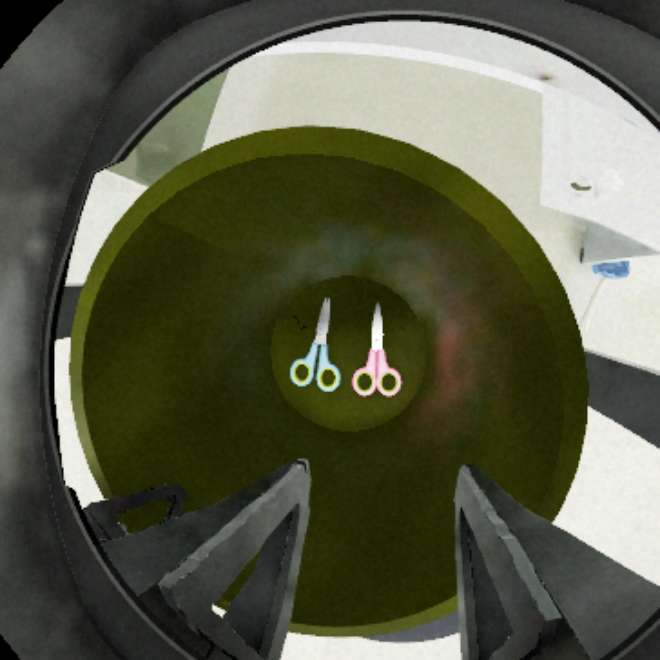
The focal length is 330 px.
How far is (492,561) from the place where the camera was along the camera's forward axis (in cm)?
4.3

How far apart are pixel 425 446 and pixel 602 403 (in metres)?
0.190

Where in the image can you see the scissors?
(303,383)

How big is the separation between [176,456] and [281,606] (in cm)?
20.9

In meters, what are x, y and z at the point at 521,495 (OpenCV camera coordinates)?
(0.104, 0.093, 0.142)

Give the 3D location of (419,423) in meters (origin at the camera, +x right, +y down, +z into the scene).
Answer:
(0.100, 0.106, 0.349)

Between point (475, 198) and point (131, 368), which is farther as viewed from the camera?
point (131, 368)

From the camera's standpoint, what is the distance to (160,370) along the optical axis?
23.6cm

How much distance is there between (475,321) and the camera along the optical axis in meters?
0.208

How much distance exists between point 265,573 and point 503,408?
0.177 metres

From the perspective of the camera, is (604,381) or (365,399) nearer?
(604,381)

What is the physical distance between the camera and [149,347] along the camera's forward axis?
8.63 inches

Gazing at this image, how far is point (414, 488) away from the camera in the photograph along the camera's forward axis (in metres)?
0.260

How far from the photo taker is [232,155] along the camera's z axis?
135mm

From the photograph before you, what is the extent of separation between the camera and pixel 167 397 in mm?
245

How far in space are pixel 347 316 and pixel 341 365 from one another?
6.5 centimetres

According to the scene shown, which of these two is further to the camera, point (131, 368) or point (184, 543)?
point (131, 368)

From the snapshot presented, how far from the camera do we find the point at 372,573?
0.189 metres
